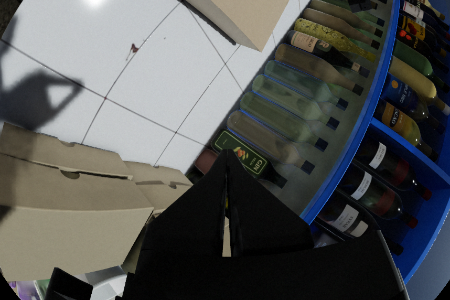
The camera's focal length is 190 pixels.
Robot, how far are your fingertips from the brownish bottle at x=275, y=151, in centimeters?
Around 39.8 centimeters, I'd say.

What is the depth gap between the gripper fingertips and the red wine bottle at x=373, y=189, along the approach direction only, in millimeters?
Approximately 112 millimeters.

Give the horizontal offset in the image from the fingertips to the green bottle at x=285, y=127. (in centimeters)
Estimate: 15.9 centimeters right.

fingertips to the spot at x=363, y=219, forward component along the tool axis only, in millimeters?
That'd be 68 millimeters.

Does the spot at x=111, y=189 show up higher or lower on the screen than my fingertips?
The spot at x=111, y=189 is lower in the photo.

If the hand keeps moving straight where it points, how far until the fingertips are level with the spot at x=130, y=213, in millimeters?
Approximately 21 millimeters.

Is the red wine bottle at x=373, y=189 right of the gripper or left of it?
I'd say right.

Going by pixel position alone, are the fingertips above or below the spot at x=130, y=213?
The fingertips appear above the spot at x=130, y=213 in the photo.

